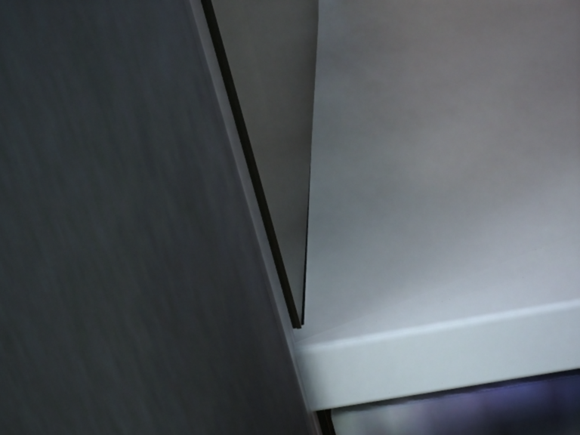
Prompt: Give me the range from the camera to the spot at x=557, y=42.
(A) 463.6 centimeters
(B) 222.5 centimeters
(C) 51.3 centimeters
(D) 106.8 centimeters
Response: (C)

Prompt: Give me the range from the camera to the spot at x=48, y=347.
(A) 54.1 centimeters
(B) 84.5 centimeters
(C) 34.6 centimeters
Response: (C)

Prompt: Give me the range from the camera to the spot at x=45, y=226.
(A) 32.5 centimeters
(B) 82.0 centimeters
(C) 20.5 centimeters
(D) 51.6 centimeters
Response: (A)

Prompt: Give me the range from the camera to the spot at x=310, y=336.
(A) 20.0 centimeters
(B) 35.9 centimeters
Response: (B)

